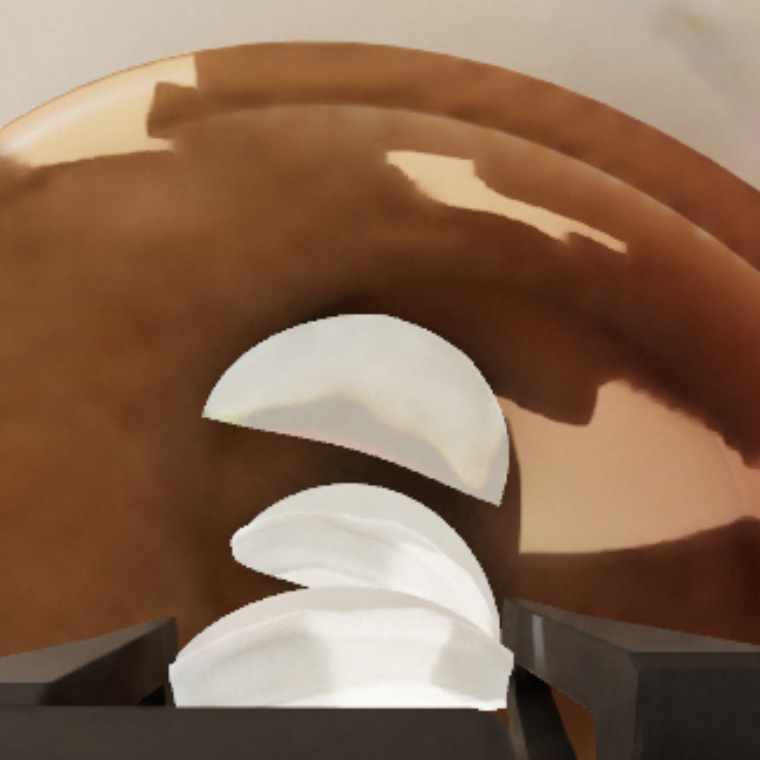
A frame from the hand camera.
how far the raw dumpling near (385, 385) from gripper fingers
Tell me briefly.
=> Looks like 54 mm.
